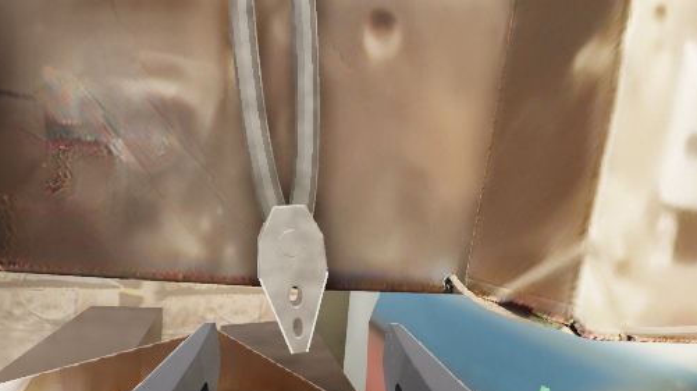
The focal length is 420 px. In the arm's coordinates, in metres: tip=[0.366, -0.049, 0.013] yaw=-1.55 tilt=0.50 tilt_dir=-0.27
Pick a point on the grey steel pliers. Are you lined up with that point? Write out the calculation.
Grey steel pliers: pixel (290, 252)
Where the gripper would land: (281, 300)
Gap right in the image ≈ 0.003 m
Gap up in the image ≈ 0.018 m
Image right, in the arm's axes = (cos(yaw), sin(yaw)) = (cos(-1.55), sin(-1.55)) = (0.021, -1.000)
Image up, in the arm's axes = (-sin(yaw), cos(yaw)) = (1.000, 0.021)
Move = gap right · image right + gap up · image up = 0.003 · (0.021, -1.000) + 0.018 · (1.000, 0.021) = (0.018, -0.003) m
Target = tip + move = (0.366, -0.049) + (0.018, -0.003) = (0.384, -0.052) m
Distance to move = √(0.018² + (-0.003)²) = 0.018 m
Lined up (within 0.02 m)? 0.018 < 0.02, so yes
